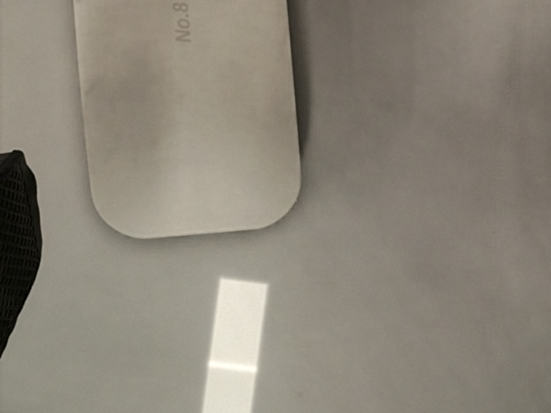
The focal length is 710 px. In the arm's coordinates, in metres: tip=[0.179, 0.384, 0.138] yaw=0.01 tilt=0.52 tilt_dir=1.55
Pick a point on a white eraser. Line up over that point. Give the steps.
White eraser: at (155, 122)
Spot straight below the gripper: (308, 168)
Offset right in the picture ≈ -0.043 m
Offset up in the picture ≈ 0.014 m
Picture right, in the arm's axes = (cos(yaw), sin(yaw)) = (cos(0.01), sin(0.01)) = (1.000, 0.010)
Picture up, in the arm's axes = (-sin(yaw), cos(yaw)) = (-0.010, 1.000)
Move = offset right × picture right + offset up × picture up = -0.043 × (1.000, 0.010) + 0.014 × (-0.010, 1.000) = (-0.043, 0.014) m
Target = tip + move = (0.179, 0.384) + (-0.043, 0.014) = (0.136, 0.398) m
Distance to move = √((-0.043)² + 0.014²) = 0.045 m
Lined up before the move (within 0.02 m)? 0.045 ≥ 0.02, so no
